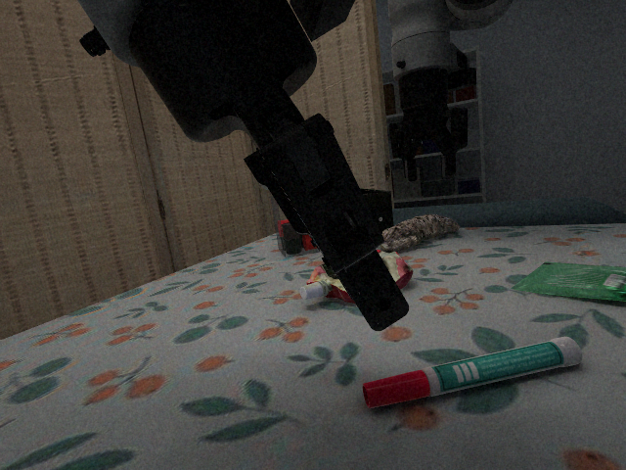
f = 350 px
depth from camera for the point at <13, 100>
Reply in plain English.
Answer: Along the camera's viewing axis, the point at <13, 100> is 69.1 cm out.
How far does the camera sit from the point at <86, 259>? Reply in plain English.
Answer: The camera sees the point at <86, 259> at a depth of 77.8 cm.
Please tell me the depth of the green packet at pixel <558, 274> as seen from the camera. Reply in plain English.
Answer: Along the camera's viewing axis, the green packet at pixel <558, 274> is 35.4 cm out.
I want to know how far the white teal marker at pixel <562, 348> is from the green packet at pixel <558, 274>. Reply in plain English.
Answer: The white teal marker at pixel <562, 348> and the green packet at pixel <558, 274> sit about 16.8 cm from each other.
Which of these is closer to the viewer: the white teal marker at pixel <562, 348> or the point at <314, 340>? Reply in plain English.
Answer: Of the white teal marker at pixel <562, 348> and the point at <314, 340>, the shallower in depth is the white teal marker at pixel <562, 348>.
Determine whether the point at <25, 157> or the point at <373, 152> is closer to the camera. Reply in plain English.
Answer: Between the point at <373, 152> and the point at <25, 157>, the nearer to the camera turns out to be the point at <25, 157>.
